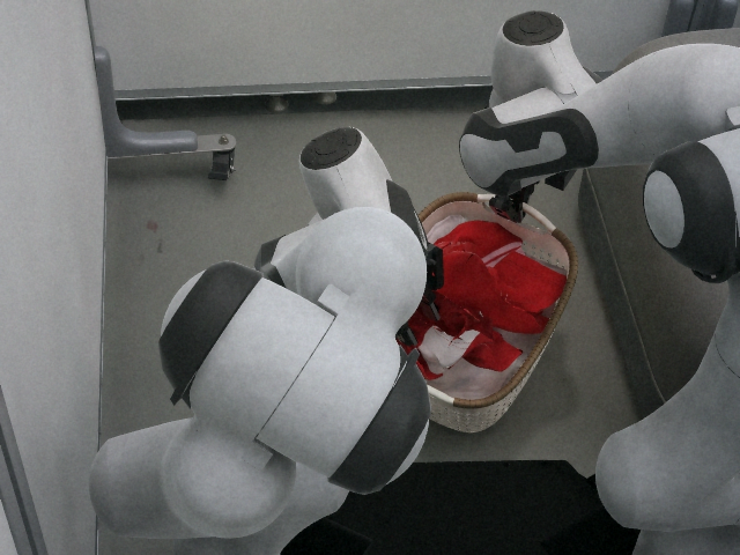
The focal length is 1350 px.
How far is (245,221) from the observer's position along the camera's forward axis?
206.1 centimetres

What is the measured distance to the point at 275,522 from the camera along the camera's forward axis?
1.303m

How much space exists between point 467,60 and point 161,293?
631 millimetres

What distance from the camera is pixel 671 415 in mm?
1292

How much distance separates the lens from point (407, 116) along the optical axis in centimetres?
225.3

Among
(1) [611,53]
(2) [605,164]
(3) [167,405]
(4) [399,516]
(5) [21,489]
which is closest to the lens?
(5) [21,489]

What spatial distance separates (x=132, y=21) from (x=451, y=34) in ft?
1.627

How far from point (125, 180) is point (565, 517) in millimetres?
924

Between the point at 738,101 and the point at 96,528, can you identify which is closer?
the point at 738,101

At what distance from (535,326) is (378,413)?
0.760m

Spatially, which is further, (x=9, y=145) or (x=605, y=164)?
(x=605, y=164)

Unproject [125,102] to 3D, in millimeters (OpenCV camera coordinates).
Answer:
(-406, -290, 2239)

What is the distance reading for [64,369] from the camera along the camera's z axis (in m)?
1.395

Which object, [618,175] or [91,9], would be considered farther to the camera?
[91,9]

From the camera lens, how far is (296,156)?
7.116ft

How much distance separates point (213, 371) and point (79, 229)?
67.8 cm

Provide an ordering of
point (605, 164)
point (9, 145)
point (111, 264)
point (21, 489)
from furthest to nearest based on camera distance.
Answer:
point (111, 264), point (605, 164), point (9, 145), point (21, 489)

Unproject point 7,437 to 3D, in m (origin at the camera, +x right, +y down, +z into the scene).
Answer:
(-0.275, 0.121, 1.023)

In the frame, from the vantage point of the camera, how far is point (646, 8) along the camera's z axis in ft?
7.018

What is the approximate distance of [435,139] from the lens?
221.6cm

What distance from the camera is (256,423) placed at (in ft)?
3.277

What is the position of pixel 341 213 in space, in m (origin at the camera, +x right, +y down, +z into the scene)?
(-0.023, -0.053, 1.120)

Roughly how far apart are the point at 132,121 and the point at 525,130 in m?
0.986
